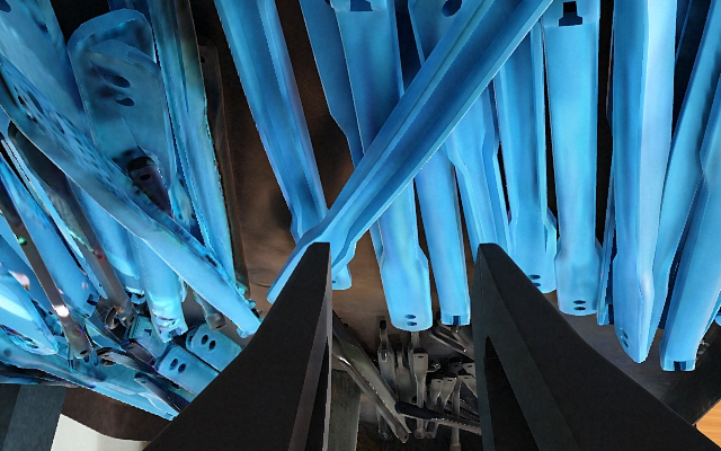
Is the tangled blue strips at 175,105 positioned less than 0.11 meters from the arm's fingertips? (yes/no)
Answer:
yes
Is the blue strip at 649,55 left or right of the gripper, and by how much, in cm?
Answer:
right by 3.5 centimeters
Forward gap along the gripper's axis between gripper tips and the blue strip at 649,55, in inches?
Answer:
about 0.4 inches
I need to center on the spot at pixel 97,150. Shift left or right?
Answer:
left
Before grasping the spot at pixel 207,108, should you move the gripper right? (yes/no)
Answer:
no
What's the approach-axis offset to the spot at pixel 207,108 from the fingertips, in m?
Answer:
about 0.034 meters
